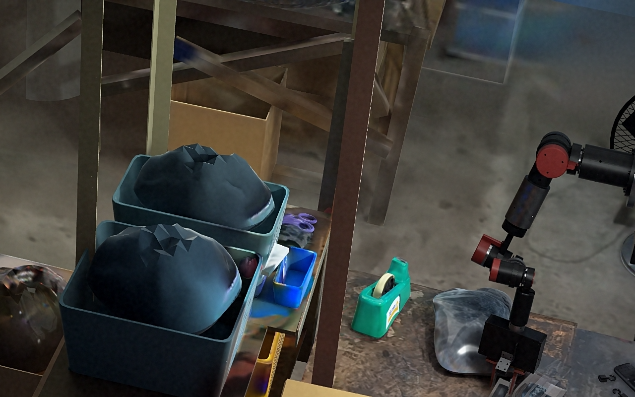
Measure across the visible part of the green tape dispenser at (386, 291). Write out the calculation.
Real size ≈ 21.7 cm
Opposite edges: (359, 332), (407, 262)
Size in pixels = sqrt((407 - 359)^2 + (332 - 262)^2) = 85 px
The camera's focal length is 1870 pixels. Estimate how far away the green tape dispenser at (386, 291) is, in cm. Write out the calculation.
Depth = focal length * real size / size in pixels = 1870 * 21.7 / 85 = 477.4 cm
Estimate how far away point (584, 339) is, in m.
4.599
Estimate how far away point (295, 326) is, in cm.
410.4
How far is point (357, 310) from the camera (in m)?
4.493
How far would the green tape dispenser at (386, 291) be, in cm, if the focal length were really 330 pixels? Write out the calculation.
Depth = focal length * real size / size in pixels = 330 * 21.7 / 85 = 84.2 cm
